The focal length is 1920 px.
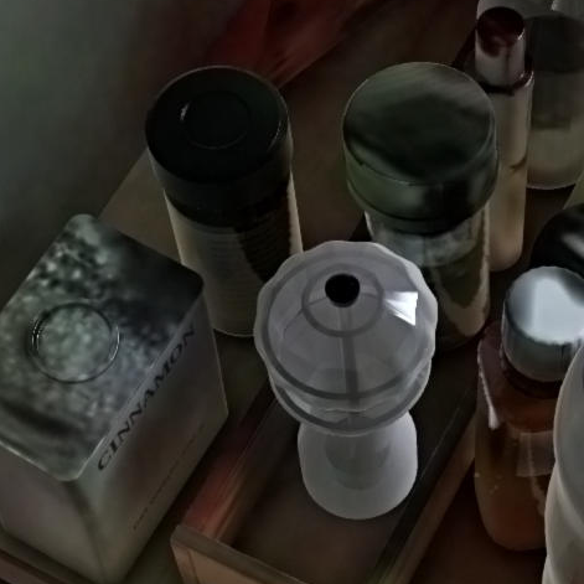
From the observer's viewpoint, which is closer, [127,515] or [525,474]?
[525,474]

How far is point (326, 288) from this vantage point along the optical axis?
0.598 metres

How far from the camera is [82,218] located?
2.153ft

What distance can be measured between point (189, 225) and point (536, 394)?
0.492 ft

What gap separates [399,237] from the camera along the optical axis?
658mm

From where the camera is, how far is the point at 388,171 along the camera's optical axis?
2.037ft

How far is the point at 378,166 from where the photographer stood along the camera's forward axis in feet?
2.040

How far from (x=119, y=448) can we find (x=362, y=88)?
0.143m

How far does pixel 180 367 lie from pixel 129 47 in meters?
0.150

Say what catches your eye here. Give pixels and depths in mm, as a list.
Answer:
- rectangular tin (84, 482): 622 mm

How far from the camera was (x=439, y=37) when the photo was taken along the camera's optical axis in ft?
2.686

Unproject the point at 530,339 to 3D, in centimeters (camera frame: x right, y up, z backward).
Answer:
(7.1, -1.4, -57.5)

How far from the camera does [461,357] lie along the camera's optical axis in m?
0.734

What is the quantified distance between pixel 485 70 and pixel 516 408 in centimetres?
11.7

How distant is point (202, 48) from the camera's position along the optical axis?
81.0cm

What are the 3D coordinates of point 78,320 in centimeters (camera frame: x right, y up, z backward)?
(-7.0, -0.9, -63.7)
